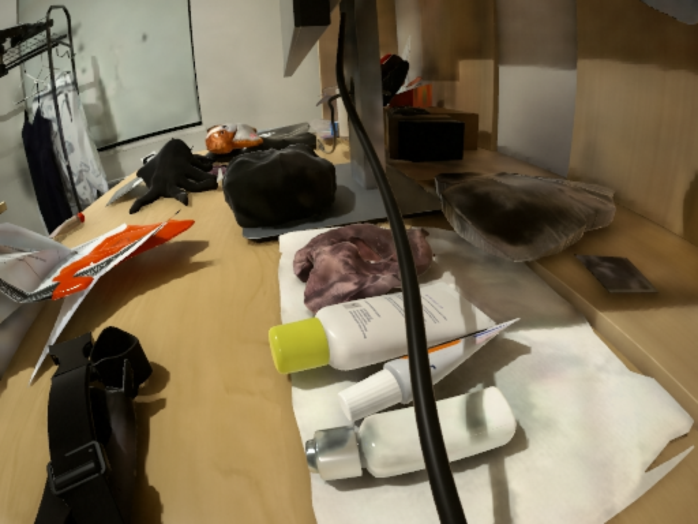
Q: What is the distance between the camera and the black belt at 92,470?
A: About 85 mm.
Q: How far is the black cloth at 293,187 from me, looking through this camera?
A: About 308 mm.
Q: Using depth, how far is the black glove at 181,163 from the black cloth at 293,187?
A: About 301 mm.
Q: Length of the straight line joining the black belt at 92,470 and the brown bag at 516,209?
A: About 306 mm.
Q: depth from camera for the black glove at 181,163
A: About 493 mm.
